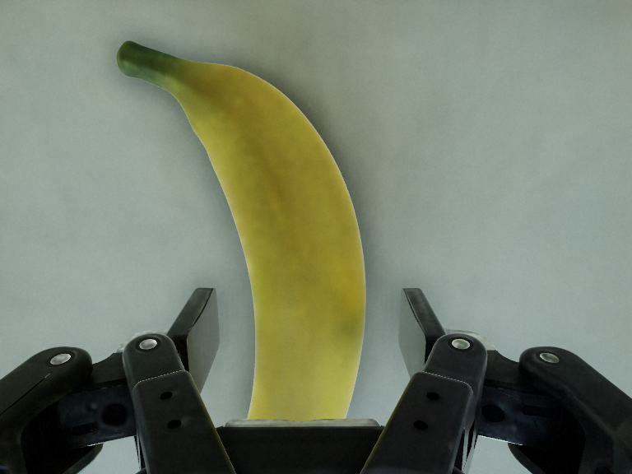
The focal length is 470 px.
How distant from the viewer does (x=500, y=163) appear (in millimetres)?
167

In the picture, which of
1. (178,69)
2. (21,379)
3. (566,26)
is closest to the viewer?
(21,379)

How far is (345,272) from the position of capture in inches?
5.46

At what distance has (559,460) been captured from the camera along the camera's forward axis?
10.7 centimetres

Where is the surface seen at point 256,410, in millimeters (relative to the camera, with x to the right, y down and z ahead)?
(-20, 59, 158)

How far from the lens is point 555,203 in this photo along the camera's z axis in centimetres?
17.1

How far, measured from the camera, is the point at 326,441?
0.278 feet

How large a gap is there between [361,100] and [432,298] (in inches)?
3.12

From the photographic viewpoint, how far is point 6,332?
18.5 centimetres

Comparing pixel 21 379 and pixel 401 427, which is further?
pixel 21 379

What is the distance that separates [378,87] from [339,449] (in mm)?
119

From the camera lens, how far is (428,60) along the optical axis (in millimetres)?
157

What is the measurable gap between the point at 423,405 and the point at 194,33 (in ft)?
0.444

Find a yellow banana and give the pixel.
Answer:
(308, 303)

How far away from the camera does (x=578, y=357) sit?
10.7cm

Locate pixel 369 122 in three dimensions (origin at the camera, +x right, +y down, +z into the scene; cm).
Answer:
(1.9, -4.0, 16.3)

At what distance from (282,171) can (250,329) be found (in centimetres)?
8.0

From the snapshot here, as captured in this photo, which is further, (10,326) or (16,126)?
(10,326)
